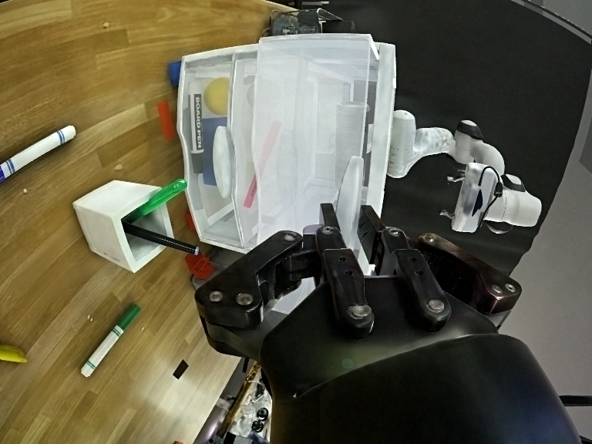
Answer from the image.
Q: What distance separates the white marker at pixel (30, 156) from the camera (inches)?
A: Close to 6 in.
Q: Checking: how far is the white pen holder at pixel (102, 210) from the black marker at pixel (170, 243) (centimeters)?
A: Best guess: 8 cm.
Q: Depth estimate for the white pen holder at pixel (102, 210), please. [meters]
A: Looks like 0.21 m.
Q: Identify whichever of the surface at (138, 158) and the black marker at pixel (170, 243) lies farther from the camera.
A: Farther: the surface at (138, 158)
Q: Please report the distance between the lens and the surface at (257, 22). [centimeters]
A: Close to 48 cm.
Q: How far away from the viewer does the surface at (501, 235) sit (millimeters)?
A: Roughly 1214 mm from the viewpoint.
